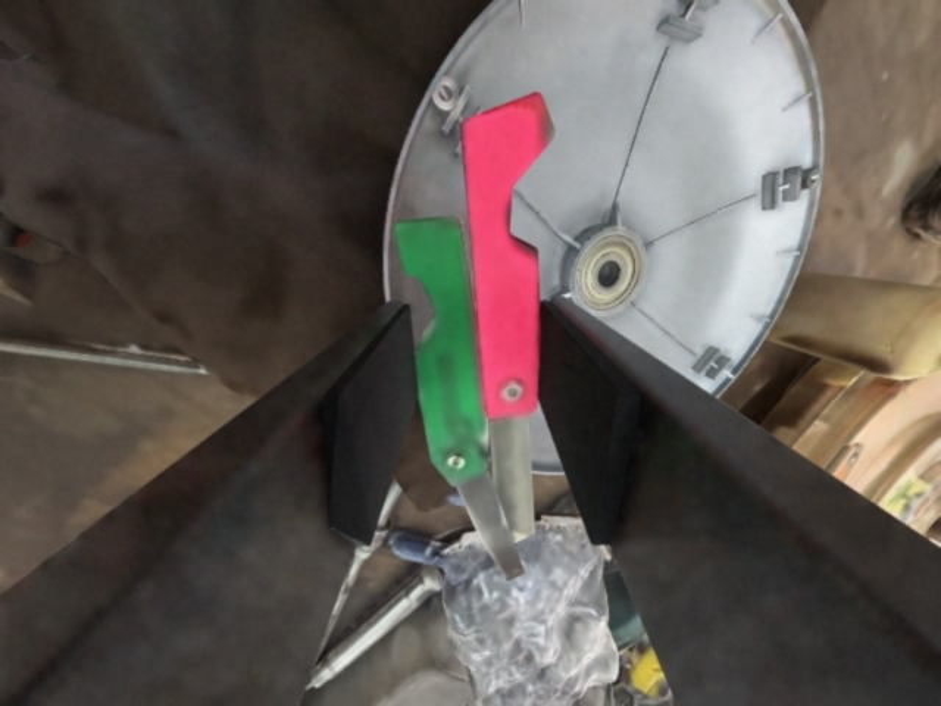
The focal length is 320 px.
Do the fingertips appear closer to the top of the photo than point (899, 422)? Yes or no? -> Yes.
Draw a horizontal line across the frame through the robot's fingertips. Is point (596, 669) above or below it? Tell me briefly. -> In the frame, point (596, 669) is below the robot's fingertips.
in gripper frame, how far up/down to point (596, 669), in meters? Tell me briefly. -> Shift 0.241 m down.
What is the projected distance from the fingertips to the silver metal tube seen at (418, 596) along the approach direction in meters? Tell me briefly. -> 0.043 m or so.
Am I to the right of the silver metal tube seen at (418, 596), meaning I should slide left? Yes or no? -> Yes
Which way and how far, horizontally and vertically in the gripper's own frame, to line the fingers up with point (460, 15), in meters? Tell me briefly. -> You'd move 0.006 m to the left and 0.101 m up.
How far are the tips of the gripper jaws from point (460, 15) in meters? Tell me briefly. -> 0.119 m away.
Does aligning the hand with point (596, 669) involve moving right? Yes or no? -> Yes
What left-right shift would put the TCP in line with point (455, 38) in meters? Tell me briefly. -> About 0.008 m to the left.
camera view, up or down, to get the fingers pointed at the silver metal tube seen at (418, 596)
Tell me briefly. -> Down, in its own frame.
